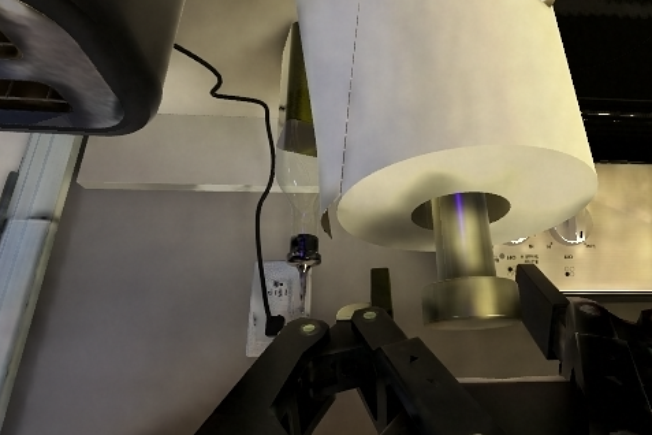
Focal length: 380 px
find the forward offset of the surface at (414, 212) from the fingertips along the tool axis
No need to be exact.
Approximately 1 cm.
Is the gripper pointing at the surface at (414, 212) tightly enough, meaning within 1 cm?
No.
